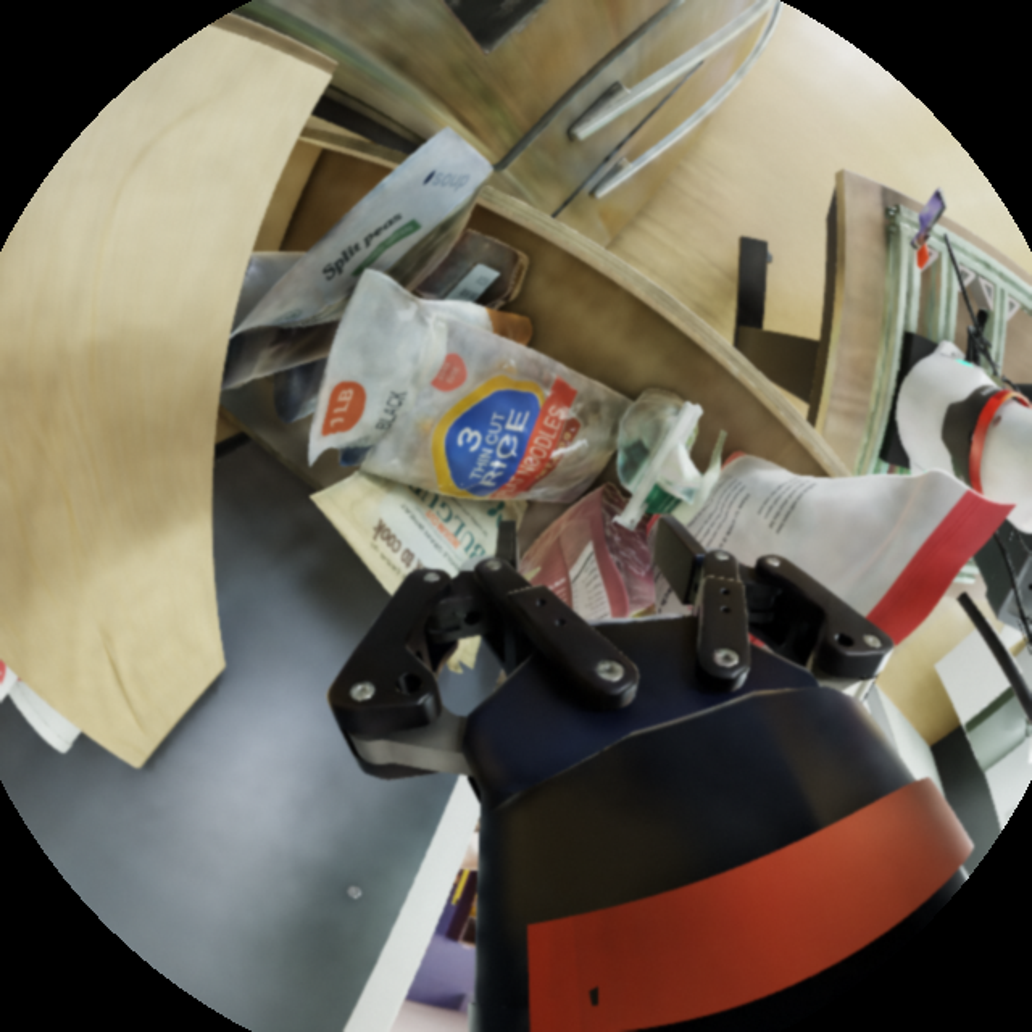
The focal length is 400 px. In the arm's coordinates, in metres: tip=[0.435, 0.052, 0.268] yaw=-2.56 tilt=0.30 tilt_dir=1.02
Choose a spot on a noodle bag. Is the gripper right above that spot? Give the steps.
Noodle bag: at (476, 421)
Going straight down, the gripper lands at: (608, 420)
Offset right in the picture ≈ -0.090 m
Offset up in the picture ≈ 0.014 m
Picture right, in the arm's axes = (cos(yaw), sin(yaw)) = (cos(-2.56), sin(-2.56)) = (-0.836, -0.549)
Picture up, in the arm's axes = (-sin(yaw), cos(yaw)) = (0.549, -0.836)
Move = offset right · picture right + offset up · picture up = -0.090 · (-0.836, -0.549) + 0.014 · (0.549, -0.836) = (0.083, 0.038) m
New position = tip + move = (0.435, 0.052) + (0.083, 0.038) = (0.518, 0.090) m
Distance to move = √(0.083² + 0.038²) = 0.091 m
Lined up (within 0.02 m)? 0.091 ≥ 0.02, so no
